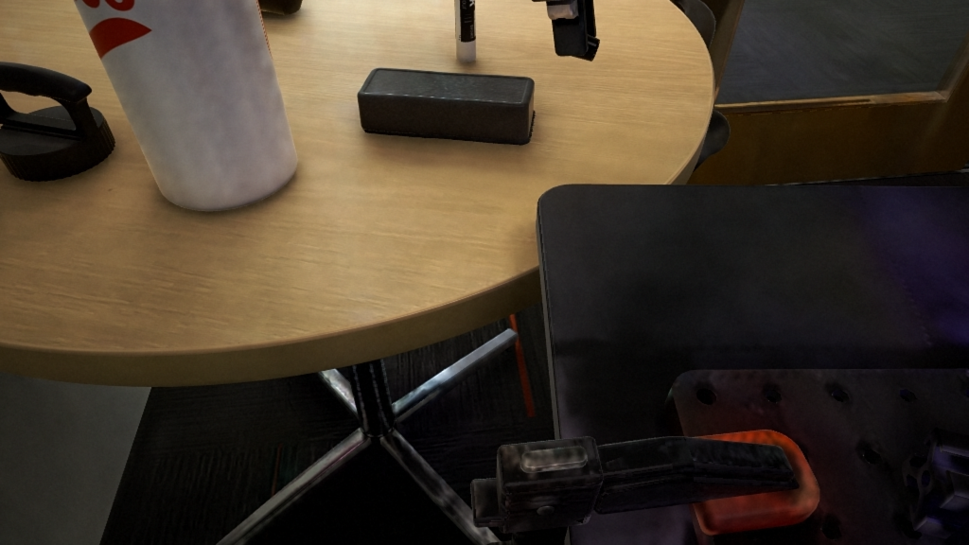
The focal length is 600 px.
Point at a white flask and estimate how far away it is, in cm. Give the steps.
Location: (202, 116)
Opposite edges: (124, 112), (276, 73)
Apparent span = √((276 - 124)² + (112 - 73)²) = 157 px
Physical span ≈ 8.7 cm
Distance = focal length × physical span / apparent span = 600 × 8.7 / 157 = 33.2 cm
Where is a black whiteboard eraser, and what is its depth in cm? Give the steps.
Location: (475, 114)
Opposite edges: (357, 100), (535, 111)
Apparent span = √((535 - 357)² + (111 - 100)²) = 178 px
Physical span ≈ 12.8 cm
Distance = focal length × physical span / apparent span = 600 × 12.8 / 178 = 43.1 cm
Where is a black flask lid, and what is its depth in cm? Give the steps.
Location: (82, 133)
Opposite edges: (57, 71), (57, 179)
Apparent span = 179 - 71 = 108 px
Physical span ≈ 7.1 cm
Distance = focal length × physical span / apparent span = 600 × 7.1 / 108 = 39.4 cm
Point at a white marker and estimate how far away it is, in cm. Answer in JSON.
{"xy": [462, 6], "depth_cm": 50.1}
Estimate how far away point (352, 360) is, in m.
0.327
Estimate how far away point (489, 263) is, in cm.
34.6
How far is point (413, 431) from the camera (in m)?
1.019
